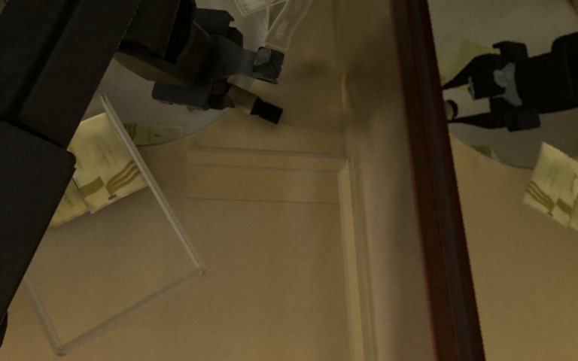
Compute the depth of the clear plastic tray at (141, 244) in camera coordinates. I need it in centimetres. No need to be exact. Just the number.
53
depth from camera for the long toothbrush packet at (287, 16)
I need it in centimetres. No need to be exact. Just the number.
66
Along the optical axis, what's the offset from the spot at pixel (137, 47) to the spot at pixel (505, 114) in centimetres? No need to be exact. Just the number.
-12
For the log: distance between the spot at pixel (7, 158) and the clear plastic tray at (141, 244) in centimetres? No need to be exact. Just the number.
24
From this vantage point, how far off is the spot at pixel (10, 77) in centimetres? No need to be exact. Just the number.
33
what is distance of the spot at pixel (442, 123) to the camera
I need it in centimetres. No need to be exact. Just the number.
37
